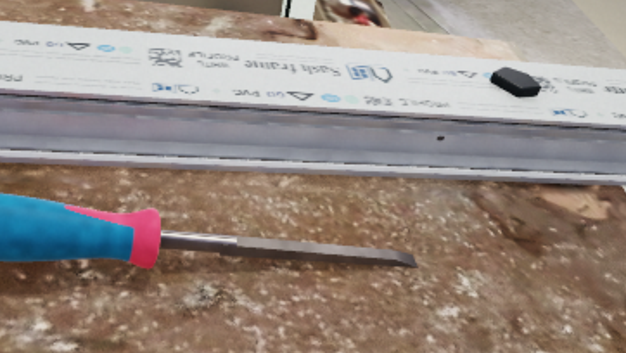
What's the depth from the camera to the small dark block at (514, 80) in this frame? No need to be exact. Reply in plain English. The camera's distance to the small dark block at (514, 80) comes out to 50 centimetres.
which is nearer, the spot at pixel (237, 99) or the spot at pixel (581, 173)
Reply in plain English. For the spot at pixel (237, 99) versus the spot at pixel (581, 173), closer to the camera is the spot at pixel (237, 99).
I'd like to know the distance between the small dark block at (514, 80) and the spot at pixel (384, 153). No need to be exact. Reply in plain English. The Euclidean distance from the small dark block at (514, 80) to the spot at pixel (384, 153) measures 10 centimetres.
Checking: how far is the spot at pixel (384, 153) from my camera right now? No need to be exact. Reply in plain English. The spot at pixel (384, 153) lies at roughly 47 centimetres from the camera.
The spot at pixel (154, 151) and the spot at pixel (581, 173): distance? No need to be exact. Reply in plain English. The spot at pixel (581, 173) lies at a distance from the spot at pixel (154, 151) of about 28 centimetres.
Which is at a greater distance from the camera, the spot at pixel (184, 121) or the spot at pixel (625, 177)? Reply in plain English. As for the spot at pixel (184, 121) and the spot at pixel (625, 177), the farther away is the spot at pixel (625, 177).
